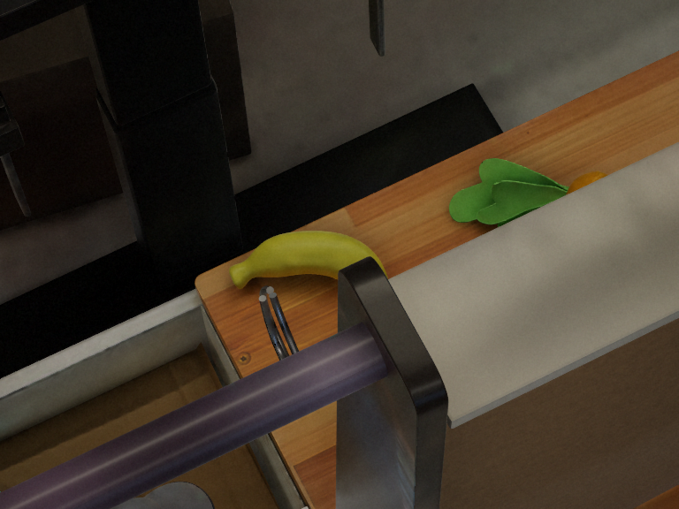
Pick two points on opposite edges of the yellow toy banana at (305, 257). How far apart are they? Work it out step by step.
Physical size ≈ 8.1 cm
Edges: (242, 261), (374, 253)
Size in pixels = √((374 − 242)² + (261 − 253)²) = 132 px
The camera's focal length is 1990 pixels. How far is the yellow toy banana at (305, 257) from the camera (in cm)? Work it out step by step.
Depth = focal length × physical size ÷ size in pixels = 1990 × 8.1 ÷ 132 = 122.1 cm
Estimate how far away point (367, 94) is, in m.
1.918
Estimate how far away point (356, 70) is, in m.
1.928
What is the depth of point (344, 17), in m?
1.951
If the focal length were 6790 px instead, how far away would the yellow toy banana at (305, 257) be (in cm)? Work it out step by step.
Depth = focal length × physical size ÷ size in pixels = 6790 × 8.1 ÷ 132 = 416.7 cm
